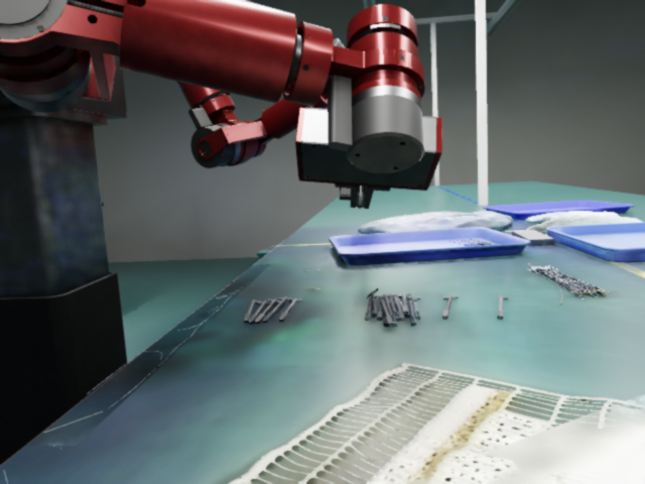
Distance from camera to the blue tray located at <405, 241>: does it exceed 80 inches? No.
Distance from camera to pixel <476, 223>: does it exceed 25 inches? Yes.
Distance from camera to pixel <282, 481>: does it exceed 30 inches? No.
